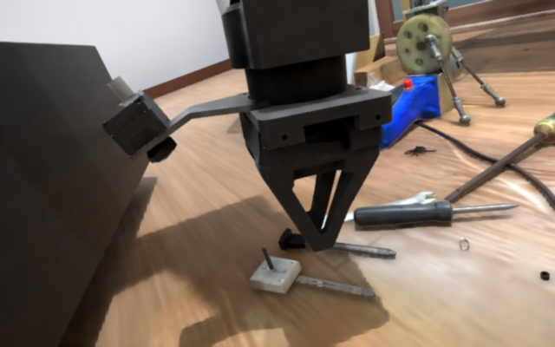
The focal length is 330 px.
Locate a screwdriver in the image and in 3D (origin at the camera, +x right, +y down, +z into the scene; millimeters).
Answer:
(427, 212), at (126, 33, 275)

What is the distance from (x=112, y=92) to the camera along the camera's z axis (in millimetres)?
534

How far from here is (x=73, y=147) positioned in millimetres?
345

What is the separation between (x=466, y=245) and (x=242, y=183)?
0.312 metres

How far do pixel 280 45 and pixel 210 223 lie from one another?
301mm

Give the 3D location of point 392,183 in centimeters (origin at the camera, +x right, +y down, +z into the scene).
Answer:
(12.6, 1.1, 35.9)

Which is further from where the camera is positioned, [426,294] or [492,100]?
[492,100]

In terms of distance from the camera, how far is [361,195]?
1.169ft

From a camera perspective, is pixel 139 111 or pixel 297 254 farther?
pixel 297 254

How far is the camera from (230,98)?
195 millimetres

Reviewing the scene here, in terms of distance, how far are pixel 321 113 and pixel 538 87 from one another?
486 millimetres

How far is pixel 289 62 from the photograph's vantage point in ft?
0.481

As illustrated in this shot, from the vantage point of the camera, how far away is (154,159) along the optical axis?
0.178 m

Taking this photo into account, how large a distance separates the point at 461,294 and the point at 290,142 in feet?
0.533

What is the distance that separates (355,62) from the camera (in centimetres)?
76.6

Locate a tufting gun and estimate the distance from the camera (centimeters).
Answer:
(434, 101), 46.5 centimeters

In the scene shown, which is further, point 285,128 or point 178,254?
point 178,254

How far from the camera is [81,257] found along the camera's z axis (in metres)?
0.287

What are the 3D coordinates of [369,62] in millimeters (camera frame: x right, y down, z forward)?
(215, -260, 760)
